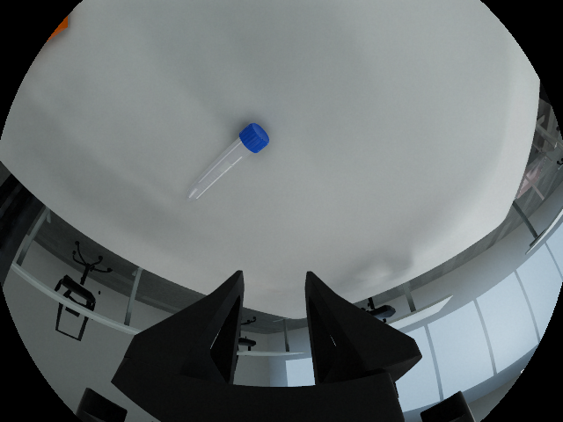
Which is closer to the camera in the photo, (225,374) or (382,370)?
(382,370)

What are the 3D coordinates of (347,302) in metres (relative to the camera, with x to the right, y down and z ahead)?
(0.026, 0.036, 0.069)

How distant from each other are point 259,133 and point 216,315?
121 millimetres

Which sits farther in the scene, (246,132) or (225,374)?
(246,132)

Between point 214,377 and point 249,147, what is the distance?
0.447 feet

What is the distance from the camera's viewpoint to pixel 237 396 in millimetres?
29

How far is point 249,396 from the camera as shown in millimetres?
29

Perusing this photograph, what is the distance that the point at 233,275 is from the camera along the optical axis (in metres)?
0.10

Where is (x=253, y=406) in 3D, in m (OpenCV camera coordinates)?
(-0.006, 0.041, 0.027)

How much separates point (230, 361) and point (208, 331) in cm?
4.1

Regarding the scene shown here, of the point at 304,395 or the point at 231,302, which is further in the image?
the point at 231,302

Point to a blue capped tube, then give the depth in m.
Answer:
[200,189], 0.168 m

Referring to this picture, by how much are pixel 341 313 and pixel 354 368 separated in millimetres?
23

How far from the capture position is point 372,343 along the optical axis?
0.139ft

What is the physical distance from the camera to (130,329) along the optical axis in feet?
3.75

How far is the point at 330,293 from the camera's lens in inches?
3.10

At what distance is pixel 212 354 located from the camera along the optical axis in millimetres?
76

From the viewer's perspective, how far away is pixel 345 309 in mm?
63
